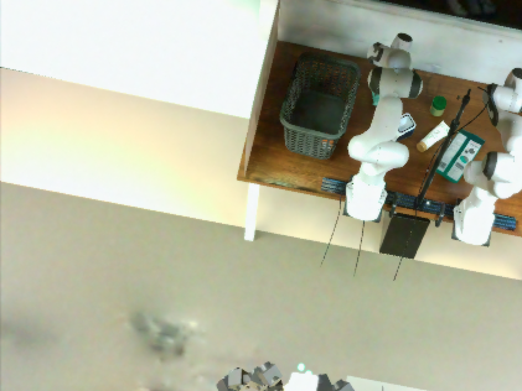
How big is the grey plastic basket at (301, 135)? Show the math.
Actual size ~ 47.1 cm
Edges: (303, 154), (332, 55)
Size in pixels = sqrt((332 - 303)**2 + (154 - 55)**2) = 103 px
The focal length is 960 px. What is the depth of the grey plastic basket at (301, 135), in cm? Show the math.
Depth = focal length * actual size / size in pixels = 960 * 47.1 / 103 = 439.0 cm
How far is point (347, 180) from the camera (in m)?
4.406
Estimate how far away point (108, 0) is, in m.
4.731
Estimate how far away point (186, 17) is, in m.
4.739
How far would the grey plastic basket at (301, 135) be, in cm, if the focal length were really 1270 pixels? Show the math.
Depth = focal length * actual size / size in pixels = 1270 * 47.1 / 103 = 580.7 cm
